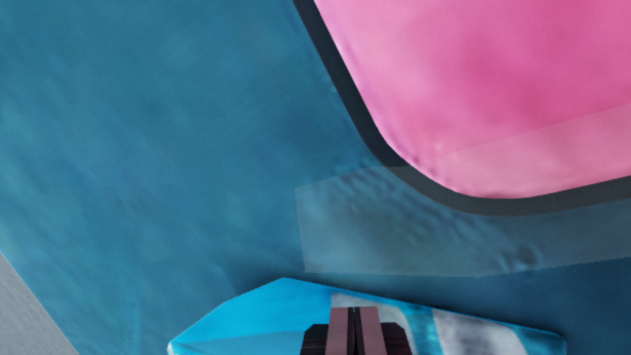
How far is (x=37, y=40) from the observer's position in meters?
0.226

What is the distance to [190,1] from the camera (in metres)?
0.183

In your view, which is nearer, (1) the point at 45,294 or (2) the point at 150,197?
(2) the point at 150,197

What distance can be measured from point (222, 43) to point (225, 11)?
0.037ft

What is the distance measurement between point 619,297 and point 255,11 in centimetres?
15.2

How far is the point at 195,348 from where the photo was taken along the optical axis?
19.2 centimetres

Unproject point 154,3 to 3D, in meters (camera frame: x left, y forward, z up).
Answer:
(0.057, 0.190, 0.062)

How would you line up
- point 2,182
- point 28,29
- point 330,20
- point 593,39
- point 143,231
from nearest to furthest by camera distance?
1. point 593,39
2. point 330,20
3. point 28,29
4. point 143,231
5. point 2,182

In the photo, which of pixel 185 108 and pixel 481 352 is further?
pixel 185 108

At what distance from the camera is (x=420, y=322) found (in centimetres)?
19.1

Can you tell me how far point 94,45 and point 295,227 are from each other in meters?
0.109

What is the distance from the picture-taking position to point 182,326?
282mm

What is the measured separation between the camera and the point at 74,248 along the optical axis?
11.48 inches

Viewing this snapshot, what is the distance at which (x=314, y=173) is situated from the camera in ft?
0.635

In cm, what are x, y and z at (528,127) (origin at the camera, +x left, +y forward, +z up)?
(-6.2, 14.6, 1.5)

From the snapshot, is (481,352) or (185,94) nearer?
(481,352)

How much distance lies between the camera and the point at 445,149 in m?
0.161

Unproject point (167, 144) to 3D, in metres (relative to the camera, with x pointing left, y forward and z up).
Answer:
(0.062, 0.221, 0.014)

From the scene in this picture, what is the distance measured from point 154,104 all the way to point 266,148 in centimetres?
5.2

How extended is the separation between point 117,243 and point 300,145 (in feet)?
0.439

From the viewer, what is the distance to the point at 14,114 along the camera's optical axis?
0.843 feet

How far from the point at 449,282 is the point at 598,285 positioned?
50 millimetres

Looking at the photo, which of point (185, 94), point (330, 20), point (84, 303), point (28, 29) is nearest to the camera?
point (330, 20)
